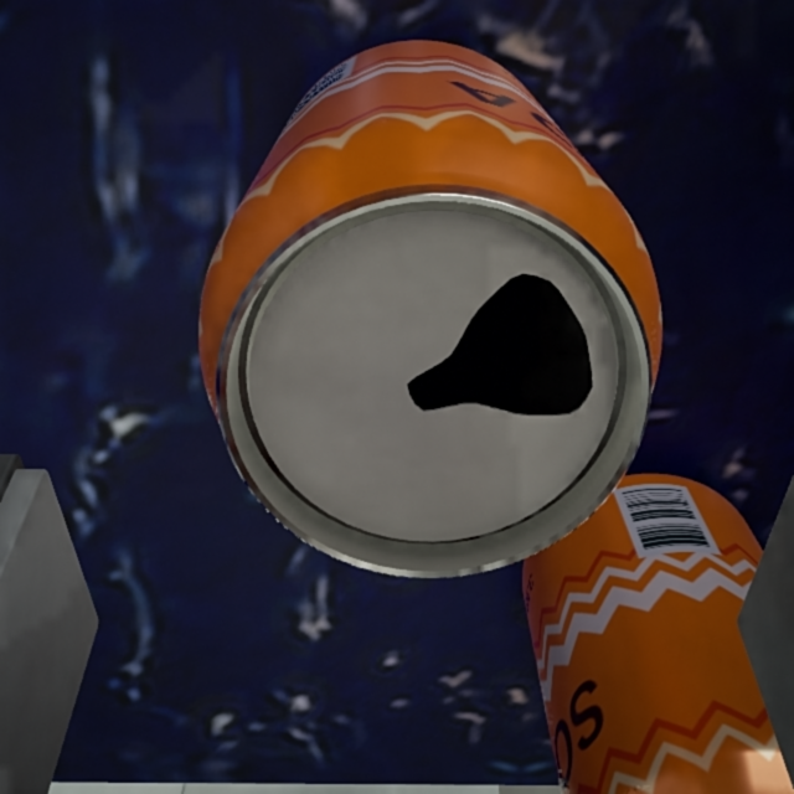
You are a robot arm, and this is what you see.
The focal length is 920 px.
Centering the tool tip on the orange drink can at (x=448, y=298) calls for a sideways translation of 0.4 cm right.
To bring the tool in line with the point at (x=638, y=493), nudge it right.
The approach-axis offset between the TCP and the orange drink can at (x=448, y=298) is 2.7 cm.
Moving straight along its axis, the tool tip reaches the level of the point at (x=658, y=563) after 7.0 cm.
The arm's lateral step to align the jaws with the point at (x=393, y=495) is 0.3 cm left.
